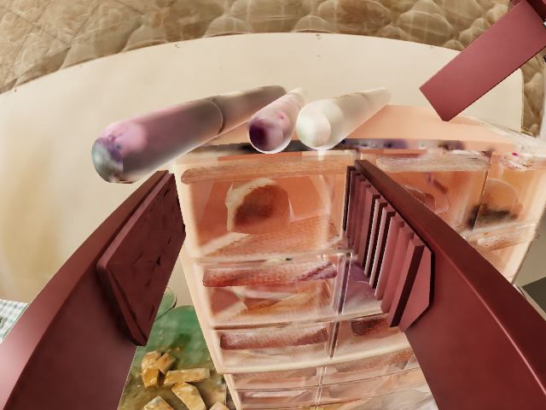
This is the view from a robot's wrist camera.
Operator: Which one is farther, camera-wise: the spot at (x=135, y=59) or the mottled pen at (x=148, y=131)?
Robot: The spot at (x=135, y=59).
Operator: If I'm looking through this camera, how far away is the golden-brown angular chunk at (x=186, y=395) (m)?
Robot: About 0.206 meters.
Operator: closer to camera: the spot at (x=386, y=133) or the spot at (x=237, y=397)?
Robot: The spot at (x=386, y=133).
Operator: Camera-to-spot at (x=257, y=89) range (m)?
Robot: About 0.115 meters.
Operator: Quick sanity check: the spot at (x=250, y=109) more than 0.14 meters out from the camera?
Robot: No.
